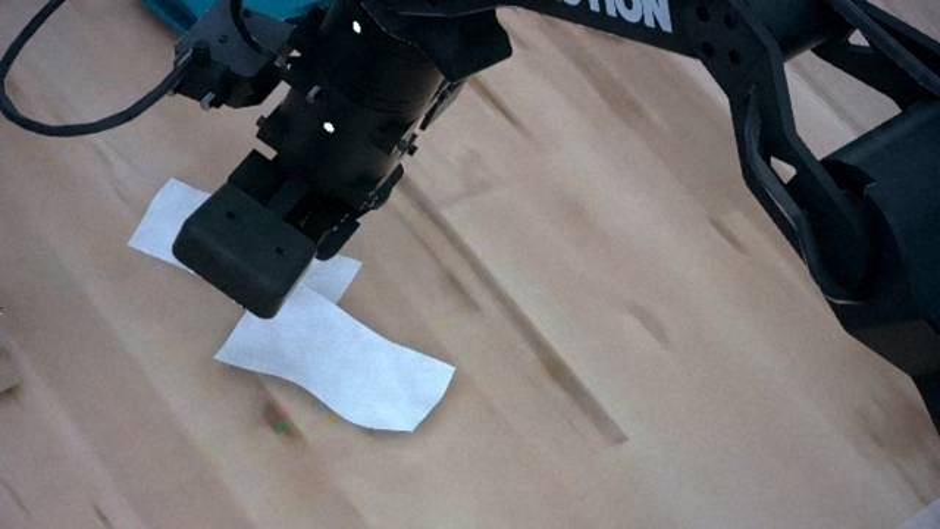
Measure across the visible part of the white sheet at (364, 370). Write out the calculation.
Actual span ≈ 10.2 cm
Edges: (243, 315), (436, 404)
Span in pixels = √((436 - 243)² + (404 - 315)²) = 213 px
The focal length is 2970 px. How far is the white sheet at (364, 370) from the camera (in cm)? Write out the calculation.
Distance from the camera = focal length · actual span / span in pixels = 2970 · 10.2 / 213 = 142.2 cm
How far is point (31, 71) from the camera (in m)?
1.494
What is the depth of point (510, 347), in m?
1.395
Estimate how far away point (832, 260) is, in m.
1.036
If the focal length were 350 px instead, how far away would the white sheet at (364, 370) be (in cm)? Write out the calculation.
Distance from the camera = focal length · actual span / span in pixels = 350 · 10.2 / 213 = 16.8 cm
